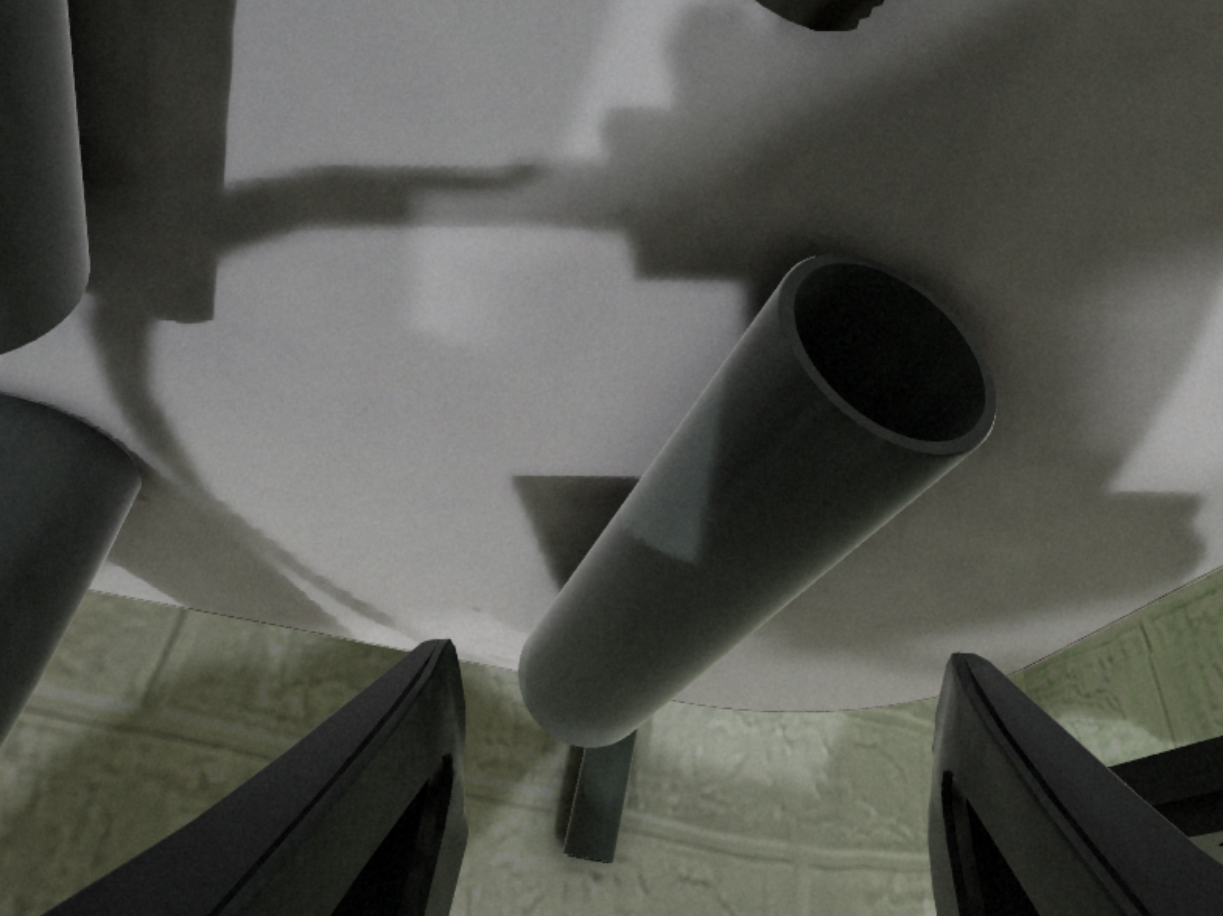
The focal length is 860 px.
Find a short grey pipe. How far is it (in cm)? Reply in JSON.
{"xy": [837, 459], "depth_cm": 8.2}
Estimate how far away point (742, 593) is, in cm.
10.3
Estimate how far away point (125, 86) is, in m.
0.083
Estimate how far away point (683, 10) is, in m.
0.075
